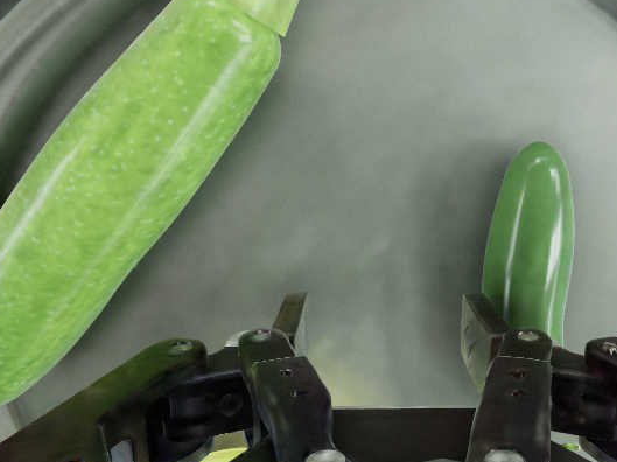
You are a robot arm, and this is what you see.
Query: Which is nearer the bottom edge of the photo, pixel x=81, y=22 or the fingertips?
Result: The fingertips are closer to the bottom edge than pixel x=81, y=22.
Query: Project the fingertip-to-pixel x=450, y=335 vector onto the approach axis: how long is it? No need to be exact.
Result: Pixel x=450, y=335: 2 cm.
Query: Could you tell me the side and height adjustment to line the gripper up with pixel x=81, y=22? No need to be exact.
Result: The move is 10 cm left and 10 cm up.
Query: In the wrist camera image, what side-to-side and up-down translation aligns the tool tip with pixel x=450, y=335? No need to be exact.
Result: 3 cm right and 2 cm down, then it's aligned.
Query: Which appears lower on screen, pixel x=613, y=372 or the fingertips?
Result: In the 2D image, pixel x=613, y=372 appears lower than the fingertips.
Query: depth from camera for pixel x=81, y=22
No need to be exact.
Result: It's roughly 17 cm from the lens.
